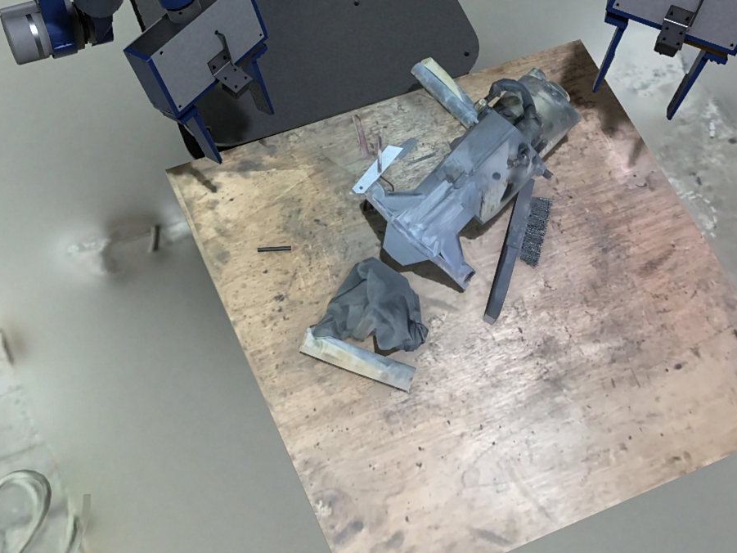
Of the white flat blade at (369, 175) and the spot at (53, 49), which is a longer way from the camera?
white flat blade at (369, 175)
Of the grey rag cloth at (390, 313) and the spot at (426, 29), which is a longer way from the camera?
spot at (426, 29)
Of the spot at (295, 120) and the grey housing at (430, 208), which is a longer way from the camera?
spot at (295, 120)
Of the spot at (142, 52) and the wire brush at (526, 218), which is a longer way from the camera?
wire brush at (526, 218)
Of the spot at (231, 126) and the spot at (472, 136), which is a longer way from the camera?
spot at (231, 126)
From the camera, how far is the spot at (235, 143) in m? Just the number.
1.36
